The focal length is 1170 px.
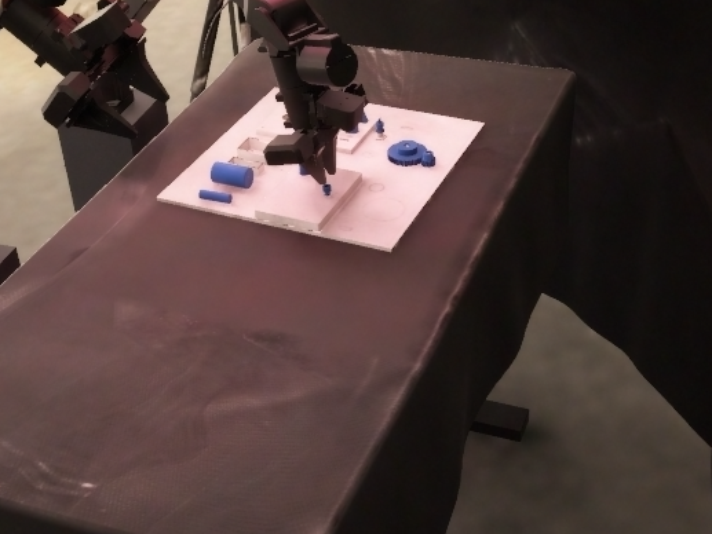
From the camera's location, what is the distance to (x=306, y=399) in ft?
4.522

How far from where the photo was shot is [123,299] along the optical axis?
1.557 m

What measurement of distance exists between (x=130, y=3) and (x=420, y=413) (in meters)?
0.814

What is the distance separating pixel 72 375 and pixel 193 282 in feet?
0.744

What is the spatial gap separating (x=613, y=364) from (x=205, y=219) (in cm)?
118.1

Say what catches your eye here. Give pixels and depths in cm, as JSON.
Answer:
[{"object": "light stand", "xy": [211, 25], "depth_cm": 222.9}, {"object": "large blue cylinder", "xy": [243, 176], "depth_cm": 174.3}, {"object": "large blue round gear", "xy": [397, 154], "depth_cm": 180.8}]

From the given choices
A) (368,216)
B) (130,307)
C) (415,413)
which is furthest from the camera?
(368,216)

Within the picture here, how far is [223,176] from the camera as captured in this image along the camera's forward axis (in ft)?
5.757

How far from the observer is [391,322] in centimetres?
149.2

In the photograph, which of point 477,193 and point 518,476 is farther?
point 518,476

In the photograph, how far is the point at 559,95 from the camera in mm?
1972

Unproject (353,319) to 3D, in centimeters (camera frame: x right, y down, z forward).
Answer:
(-0.4, 6.8, 150.0)

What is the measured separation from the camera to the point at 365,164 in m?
1.808

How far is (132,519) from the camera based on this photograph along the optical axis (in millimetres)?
1230

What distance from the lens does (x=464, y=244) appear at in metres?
1.619

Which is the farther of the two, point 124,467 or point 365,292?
point 365,292

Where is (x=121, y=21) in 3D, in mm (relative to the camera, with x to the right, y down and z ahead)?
(-266, -279, 1326)

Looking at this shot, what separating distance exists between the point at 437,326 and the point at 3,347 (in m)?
0.554
